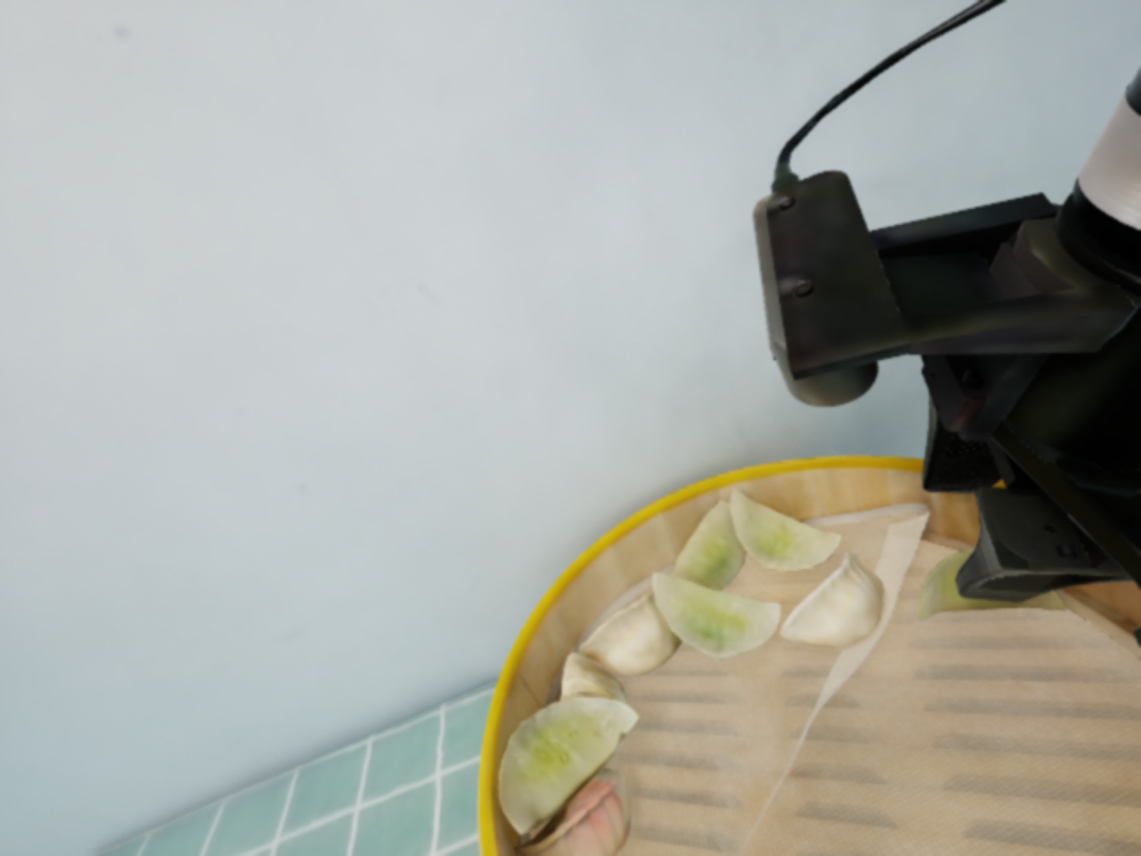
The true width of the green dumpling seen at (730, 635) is 3 cm.
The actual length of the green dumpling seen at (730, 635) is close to 5 cm.
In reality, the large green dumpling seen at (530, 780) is 3 cm wide.
